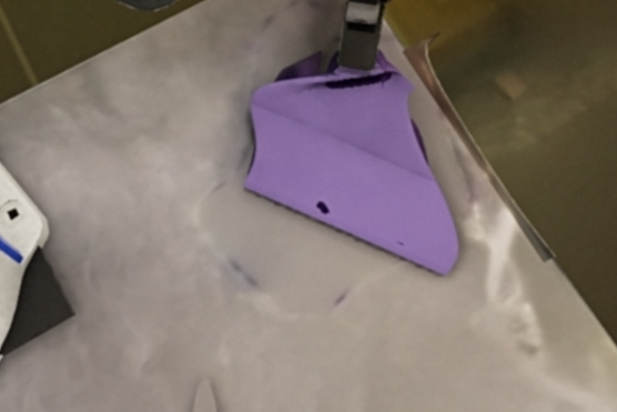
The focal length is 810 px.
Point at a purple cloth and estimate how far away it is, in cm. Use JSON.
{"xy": [378, 158], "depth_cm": 47.3}
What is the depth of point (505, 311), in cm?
45.5
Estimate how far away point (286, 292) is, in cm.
46.4
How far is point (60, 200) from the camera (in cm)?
48.8
